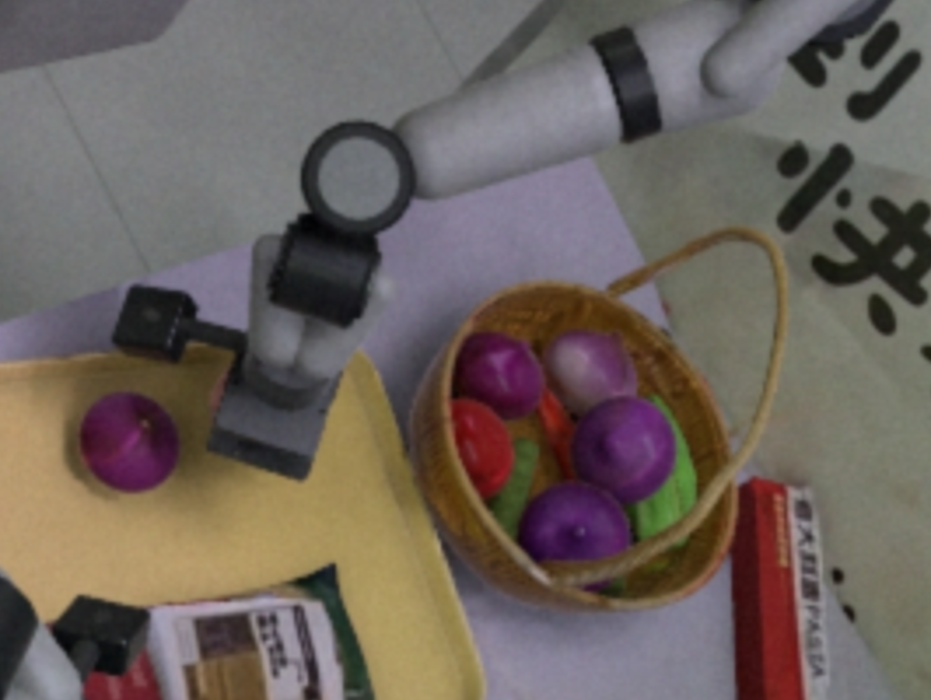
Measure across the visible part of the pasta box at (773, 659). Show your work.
Physical size: about 7.5 cm
Edges: (735, 662), (829, 656)
Apparent size = sqrt((829 - 735)^2 + (662 - 656)^2) = 94 px
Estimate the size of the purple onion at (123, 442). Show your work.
Physical size: about 6.8 cm
Edges: (77, 442), (181, 442)
Apparent size = 181 - 77 = 104 px
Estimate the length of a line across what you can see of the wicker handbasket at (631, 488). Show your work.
Physical size: about 25.5 cm
Edges: (576, 284), (663, 605)
Apparent size = sqrt((663 - 576)^2 + (605 - 284)^2) = 333 px
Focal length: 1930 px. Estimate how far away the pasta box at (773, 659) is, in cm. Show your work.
Distance from the camera = focal length * physical size / apparent size = 1930 * 7.5 / 94 = 154.0 cm
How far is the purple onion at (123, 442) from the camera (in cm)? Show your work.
Distance from the camera = focal length * physical size / apparent size = 1930 * 6.8 / 104 = 126.2 cm
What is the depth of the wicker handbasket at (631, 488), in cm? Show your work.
Distance from the camera = focal length * physical size / apparent size = 1930 * 25.5 / 333 = 147.8 cm
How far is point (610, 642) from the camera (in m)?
1.46
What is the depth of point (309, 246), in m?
1.10
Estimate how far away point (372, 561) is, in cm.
137.2
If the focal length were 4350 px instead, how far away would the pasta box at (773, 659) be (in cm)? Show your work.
Distance from the camera = focal length * physical size / apparent size = 4350 * 7.5 / 94 = 347.1 cm
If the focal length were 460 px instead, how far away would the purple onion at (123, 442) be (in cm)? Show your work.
Distance from the camera = focal length * physical size / apparent size = 460 * 6.8 / 104 = 30.1 cm
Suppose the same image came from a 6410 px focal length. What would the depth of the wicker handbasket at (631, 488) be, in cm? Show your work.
Distance from the camera = focal length * physical size / apparent size = 6410 * 25.5 / 333 = 490.9 cm
